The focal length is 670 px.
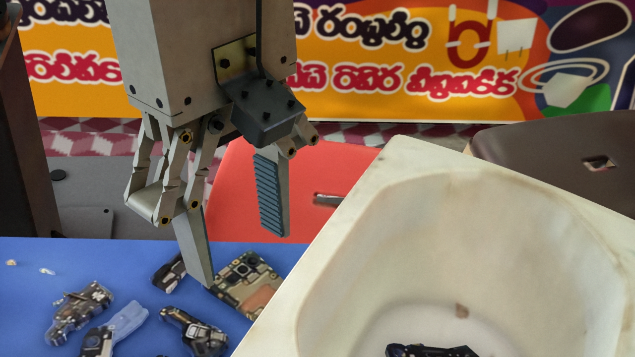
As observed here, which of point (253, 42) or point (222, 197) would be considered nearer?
point (253, 42)

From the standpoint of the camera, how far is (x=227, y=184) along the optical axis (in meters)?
0.954

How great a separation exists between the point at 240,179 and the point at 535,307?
631mm

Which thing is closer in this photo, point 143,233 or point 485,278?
point 485,278

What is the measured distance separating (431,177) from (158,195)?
5.76 inches

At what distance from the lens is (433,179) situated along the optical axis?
1.196 feet

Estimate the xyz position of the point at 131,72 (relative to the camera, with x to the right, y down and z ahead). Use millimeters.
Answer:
(-88, -50, 317)

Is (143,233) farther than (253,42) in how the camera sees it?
Yes

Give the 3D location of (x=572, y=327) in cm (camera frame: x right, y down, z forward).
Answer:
(13.5, 7.9, 35.4)

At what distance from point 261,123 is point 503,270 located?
7.06 inches

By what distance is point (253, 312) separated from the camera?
401mm

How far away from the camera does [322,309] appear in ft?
1.031

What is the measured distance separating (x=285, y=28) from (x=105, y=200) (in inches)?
34.21

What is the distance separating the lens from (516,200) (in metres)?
0.371

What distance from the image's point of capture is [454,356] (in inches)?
14.95

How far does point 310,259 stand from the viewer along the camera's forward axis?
1.001 ft

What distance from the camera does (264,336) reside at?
27.3cm
